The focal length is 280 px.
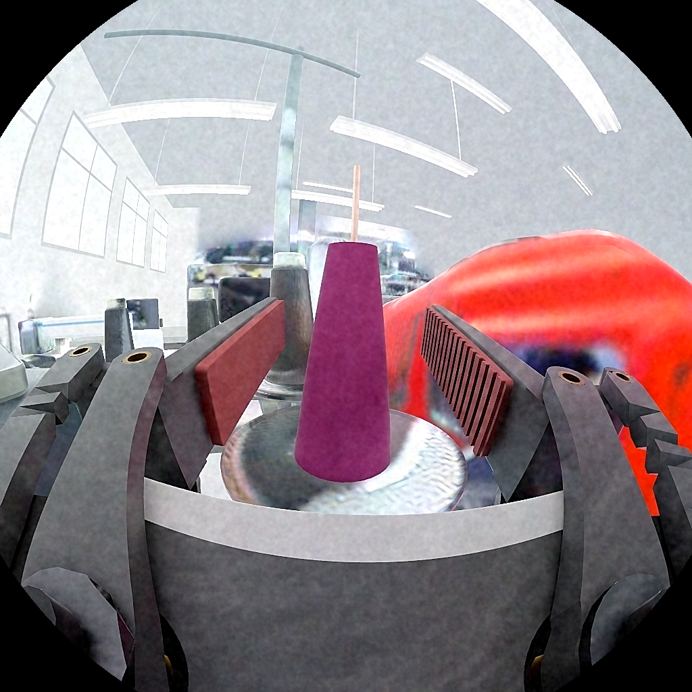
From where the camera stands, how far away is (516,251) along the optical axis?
17.2 cm

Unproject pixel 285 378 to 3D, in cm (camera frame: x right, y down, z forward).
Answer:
(-5.0, 2.7, 22.6)

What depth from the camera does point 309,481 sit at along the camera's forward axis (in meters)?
0.113

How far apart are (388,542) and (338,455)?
96mm

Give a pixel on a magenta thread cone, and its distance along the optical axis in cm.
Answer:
(347,362), 10.9 cm

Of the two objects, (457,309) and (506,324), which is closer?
(506,324)

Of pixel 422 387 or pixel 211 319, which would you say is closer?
pixel 422 387

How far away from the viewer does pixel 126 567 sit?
10mm

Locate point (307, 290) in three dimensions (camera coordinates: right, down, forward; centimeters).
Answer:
(-3.3, -4.7, 23.2)

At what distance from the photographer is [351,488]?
4.30 inches

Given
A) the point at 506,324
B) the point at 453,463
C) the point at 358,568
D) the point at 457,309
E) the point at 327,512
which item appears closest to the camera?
the point at 358,568

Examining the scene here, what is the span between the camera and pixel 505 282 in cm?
17.1

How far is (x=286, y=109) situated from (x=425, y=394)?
39.1 centimetres

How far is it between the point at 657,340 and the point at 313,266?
36.4 cm

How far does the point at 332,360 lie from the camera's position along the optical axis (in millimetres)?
110

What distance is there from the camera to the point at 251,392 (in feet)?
0.262

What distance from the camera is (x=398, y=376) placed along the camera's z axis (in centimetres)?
29.3

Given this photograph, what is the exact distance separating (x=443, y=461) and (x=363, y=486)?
0.047 m
